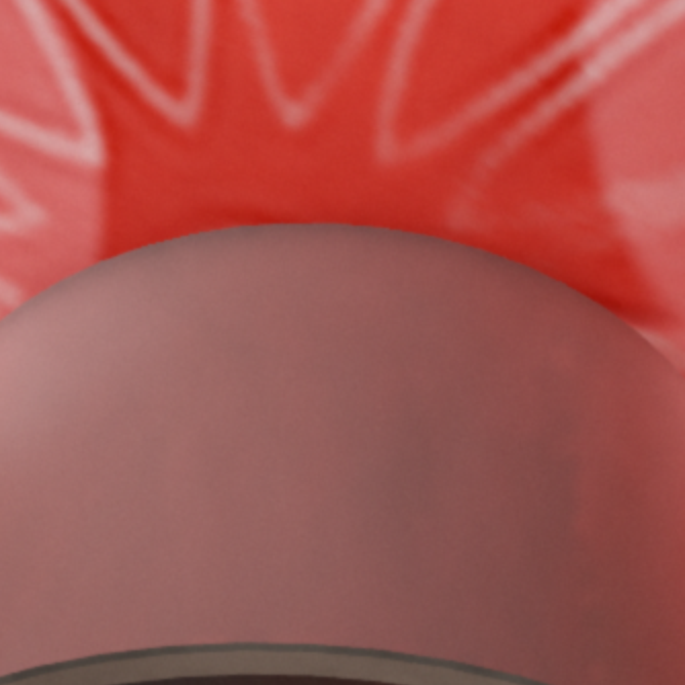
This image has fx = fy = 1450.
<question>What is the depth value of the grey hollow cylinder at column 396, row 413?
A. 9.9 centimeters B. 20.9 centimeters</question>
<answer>A</answer>
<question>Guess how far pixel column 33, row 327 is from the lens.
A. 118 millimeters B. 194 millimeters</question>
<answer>A</answer>
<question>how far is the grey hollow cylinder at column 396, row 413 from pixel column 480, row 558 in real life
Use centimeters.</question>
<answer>1.4 centimeters</answer>
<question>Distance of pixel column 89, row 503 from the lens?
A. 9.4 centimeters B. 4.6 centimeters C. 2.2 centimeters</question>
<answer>A</answer>
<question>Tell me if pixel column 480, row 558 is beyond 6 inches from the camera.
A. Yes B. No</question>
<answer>B</answer>
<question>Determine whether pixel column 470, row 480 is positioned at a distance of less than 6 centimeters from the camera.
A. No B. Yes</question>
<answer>A</answer>
